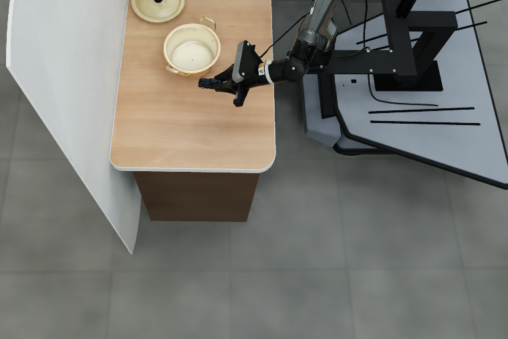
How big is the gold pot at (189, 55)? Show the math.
Actual size ≈ 16.5 cm
Edges: (163, 55), (219, 42)
Size in pixels = √((219 - 163)² + (55 - 42)²) = 57 px
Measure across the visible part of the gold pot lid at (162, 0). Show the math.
Actual size ≈ 16.7 cm
Edges: (131, 0), (184, 0)
Size in pixels = 184 - 131 = 53 px
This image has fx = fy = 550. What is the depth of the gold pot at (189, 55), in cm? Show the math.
Distance from the camera = focal length × actual size / size in pixels = 550 × 16.5 / 57 = 159.2 cm
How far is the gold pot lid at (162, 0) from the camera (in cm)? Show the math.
Distance from the camera = focal length × actual size / size in pixels = 550 × 16.7 / 53 = 173.3 cm
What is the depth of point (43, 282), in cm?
204.9
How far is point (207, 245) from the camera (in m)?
2.124
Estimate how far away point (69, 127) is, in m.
1.057
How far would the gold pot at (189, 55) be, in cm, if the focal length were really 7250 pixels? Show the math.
Distance from the camera = focal length × actual size / size in pixels = 7250 × 16.5 / 57 = 2098.7 cm
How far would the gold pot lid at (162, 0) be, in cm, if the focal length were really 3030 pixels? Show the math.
Distance from the camera = focal length × actual size / size in pixels = 3030 × 16.7 / 53 = 954.7 cm
